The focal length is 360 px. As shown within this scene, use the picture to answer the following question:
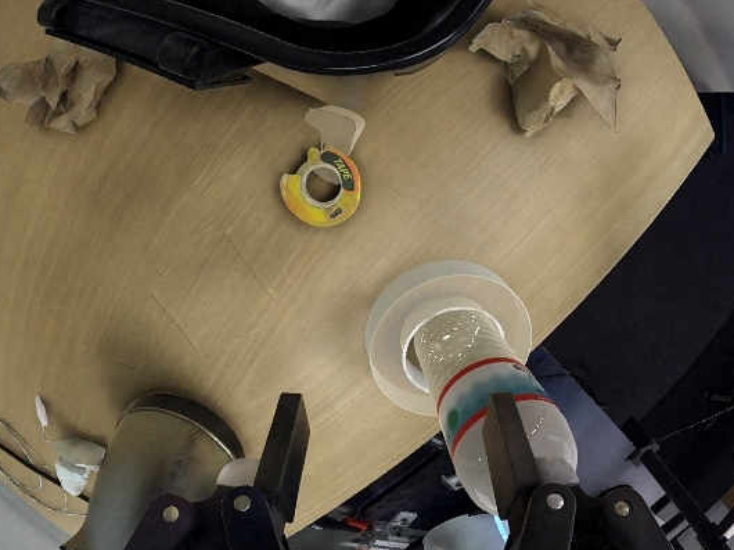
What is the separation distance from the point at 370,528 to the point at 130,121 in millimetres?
645

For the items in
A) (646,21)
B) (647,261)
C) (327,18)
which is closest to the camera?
(327,18)

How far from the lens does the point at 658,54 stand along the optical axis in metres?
0.212

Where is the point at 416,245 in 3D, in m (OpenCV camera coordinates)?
(0.036, -0.022, 0.265)

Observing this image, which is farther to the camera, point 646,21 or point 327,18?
point 646,21

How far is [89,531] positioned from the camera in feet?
0.515

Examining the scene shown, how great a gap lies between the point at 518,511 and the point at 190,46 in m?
0.148

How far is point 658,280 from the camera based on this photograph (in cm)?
120.6

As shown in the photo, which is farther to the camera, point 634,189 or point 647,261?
point 647,261

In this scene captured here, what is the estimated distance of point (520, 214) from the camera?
0.260 meters

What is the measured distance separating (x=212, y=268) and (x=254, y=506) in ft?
0.727

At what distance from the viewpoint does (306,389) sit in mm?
301

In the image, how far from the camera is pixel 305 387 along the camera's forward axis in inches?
11.79

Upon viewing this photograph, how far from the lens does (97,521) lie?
0.164 m

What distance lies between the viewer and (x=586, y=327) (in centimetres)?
125.4

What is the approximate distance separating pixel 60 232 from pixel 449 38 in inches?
13.39

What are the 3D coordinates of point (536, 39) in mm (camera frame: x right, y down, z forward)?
(116, -170, 197)

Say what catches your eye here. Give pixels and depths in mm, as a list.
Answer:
- large white ring [486,295]: 247 mm
- brown crumpled paper [553,76]: 188 mm
- crumpled tissues [89,455]: 299 mm
- small yellow tape roll [330,130]: 221 mm
